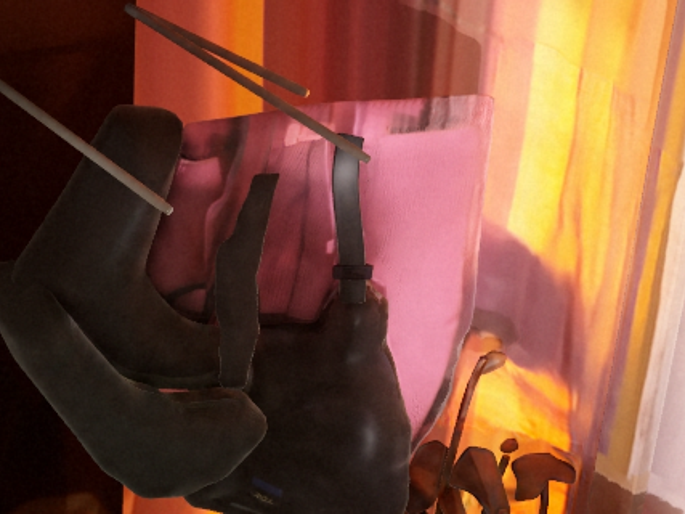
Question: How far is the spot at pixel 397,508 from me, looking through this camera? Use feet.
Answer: 7.5 feet.

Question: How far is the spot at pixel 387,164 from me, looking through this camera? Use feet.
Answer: 7.3 feet.

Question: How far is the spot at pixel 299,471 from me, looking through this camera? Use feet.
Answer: 7.4 feet.

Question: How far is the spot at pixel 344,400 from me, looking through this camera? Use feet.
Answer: 7.3 feet.

